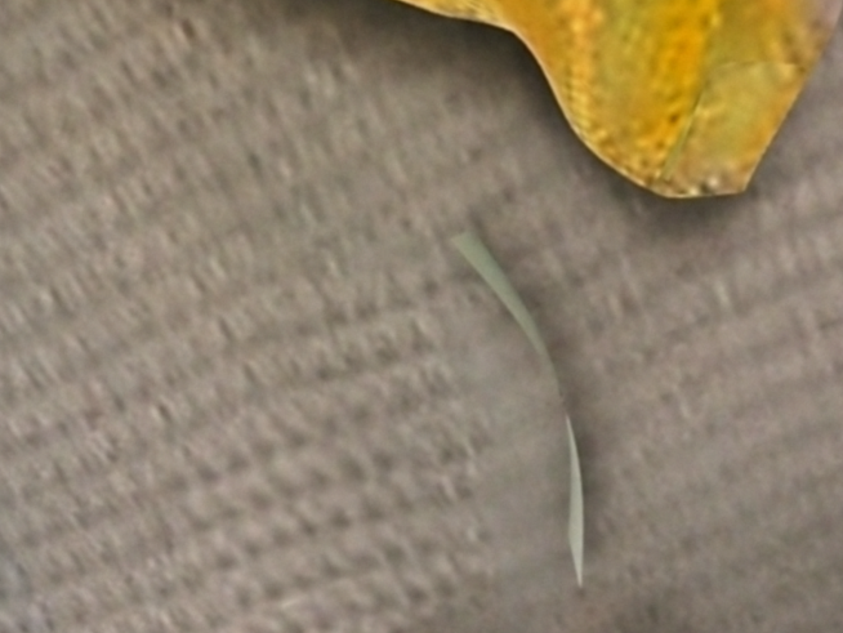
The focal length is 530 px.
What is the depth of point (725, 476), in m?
0.122
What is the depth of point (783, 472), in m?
0.122
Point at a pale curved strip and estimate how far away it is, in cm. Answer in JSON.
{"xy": [498, 276], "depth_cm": 10.7}
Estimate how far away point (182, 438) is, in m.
0.123
